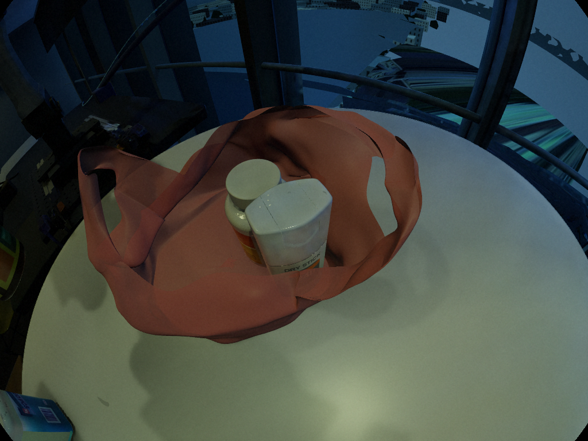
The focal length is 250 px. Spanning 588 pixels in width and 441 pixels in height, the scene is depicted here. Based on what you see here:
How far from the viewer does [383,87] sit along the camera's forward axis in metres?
0.78

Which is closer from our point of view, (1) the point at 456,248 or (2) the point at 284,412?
(2) the point at 284,412

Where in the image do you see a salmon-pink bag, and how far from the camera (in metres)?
(256,303), 0.148 metres

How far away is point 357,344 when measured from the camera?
19.0 cm

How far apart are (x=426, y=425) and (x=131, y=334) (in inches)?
11.68

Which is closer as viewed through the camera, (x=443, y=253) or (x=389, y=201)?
(x=443, y=253)

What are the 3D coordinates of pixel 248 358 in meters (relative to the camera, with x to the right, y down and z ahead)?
(-0.039, 0.120, 0.189)

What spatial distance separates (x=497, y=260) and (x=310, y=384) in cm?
24.6

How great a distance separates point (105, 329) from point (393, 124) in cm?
49.6

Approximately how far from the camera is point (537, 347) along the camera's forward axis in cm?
15.1

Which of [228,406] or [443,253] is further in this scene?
[443,253]

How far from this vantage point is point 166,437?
14.1cm

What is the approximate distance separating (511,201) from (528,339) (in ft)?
0.66

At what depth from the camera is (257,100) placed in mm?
1113

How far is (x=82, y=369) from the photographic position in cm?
17.0

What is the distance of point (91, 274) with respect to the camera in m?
0.24

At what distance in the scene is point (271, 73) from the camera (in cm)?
106.5

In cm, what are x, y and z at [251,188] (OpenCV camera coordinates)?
(-2.9, -2.2, 16.2)
